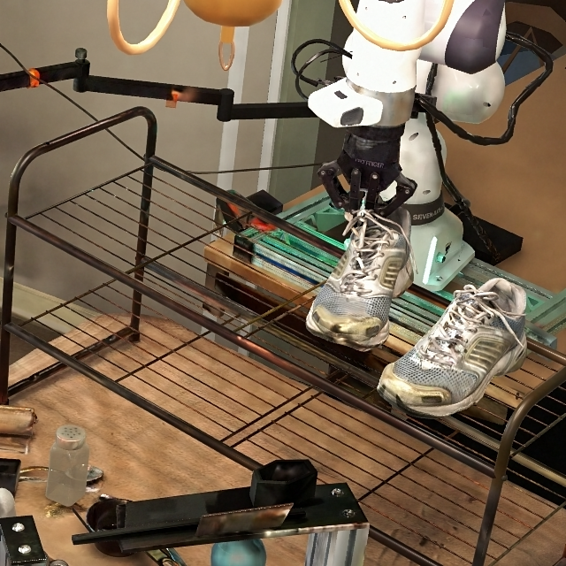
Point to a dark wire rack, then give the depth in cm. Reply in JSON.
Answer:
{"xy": [323, 355], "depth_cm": 279.4}

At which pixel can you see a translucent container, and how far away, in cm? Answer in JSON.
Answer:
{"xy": [74, 480], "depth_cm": 263.2}

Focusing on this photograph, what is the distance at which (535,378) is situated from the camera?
292.5cm

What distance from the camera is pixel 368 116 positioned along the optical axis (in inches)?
95.18

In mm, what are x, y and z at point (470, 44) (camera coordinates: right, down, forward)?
(234, -297, 2428)

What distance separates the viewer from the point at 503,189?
346.9 centimetres

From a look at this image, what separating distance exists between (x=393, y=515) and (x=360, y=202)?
0.468 meters

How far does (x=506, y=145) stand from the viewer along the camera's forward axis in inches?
142.83

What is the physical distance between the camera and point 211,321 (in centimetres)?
250.1

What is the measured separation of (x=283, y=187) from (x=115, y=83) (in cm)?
90.4

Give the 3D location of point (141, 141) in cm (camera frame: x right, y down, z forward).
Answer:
(-30.4, -30.6, 420.6)

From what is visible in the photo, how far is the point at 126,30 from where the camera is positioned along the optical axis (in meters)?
4.110

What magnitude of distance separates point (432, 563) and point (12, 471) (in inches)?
23.97

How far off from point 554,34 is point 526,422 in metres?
0.783

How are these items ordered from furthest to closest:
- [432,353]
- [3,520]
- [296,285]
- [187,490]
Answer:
[296,285] → [187,490] → [432,353] → [3,520]

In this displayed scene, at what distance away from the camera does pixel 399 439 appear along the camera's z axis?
113.76 inches

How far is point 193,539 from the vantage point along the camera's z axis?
2.189m

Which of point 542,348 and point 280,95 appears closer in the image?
point 542,348

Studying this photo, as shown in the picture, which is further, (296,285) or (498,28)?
(296,285)
